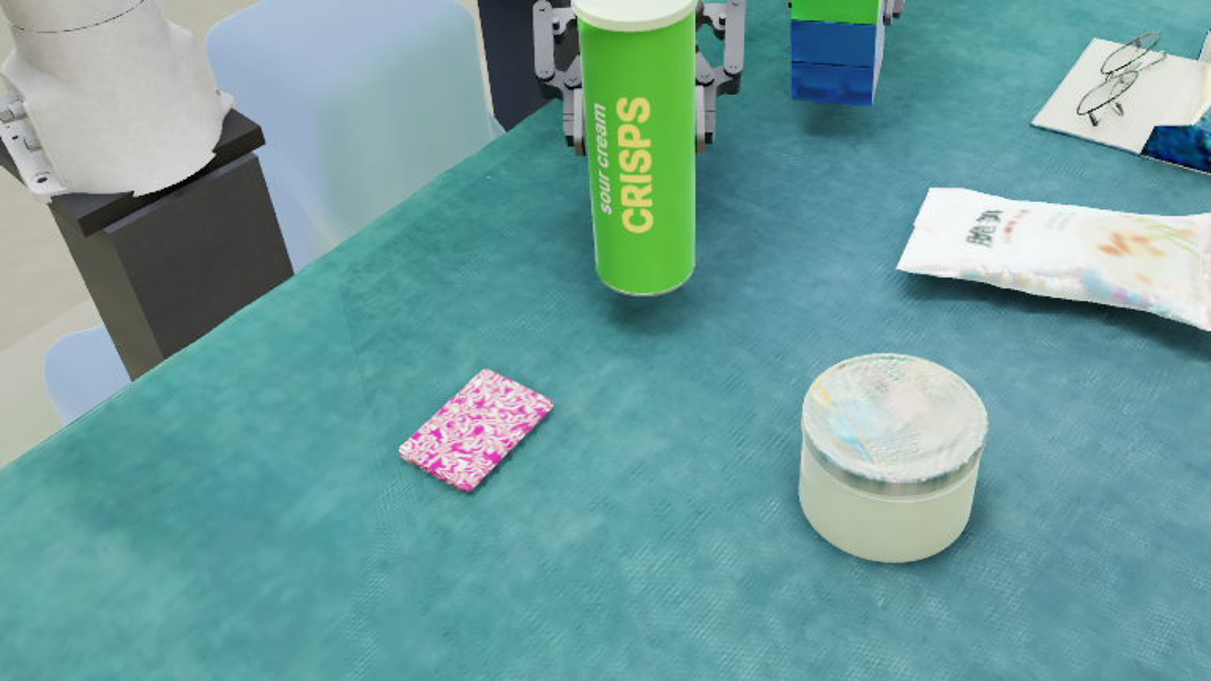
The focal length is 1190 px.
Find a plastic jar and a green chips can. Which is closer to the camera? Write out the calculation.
Plastic jar: at (863, 532), depth ≈ 65.8 cm
Green chips can: at (628, 212), depth ≈ 73.6 cm
Comparison: 65.8 < 73.6
Closer to the camera: plastic jar
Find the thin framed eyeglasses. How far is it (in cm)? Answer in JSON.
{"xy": [1106, 85], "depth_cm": 97.0}
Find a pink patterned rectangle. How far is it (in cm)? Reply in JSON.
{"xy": [458, 450], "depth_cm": 74.3}
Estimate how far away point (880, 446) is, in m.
0.644
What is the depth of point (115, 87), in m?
0.911
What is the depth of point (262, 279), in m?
1.080
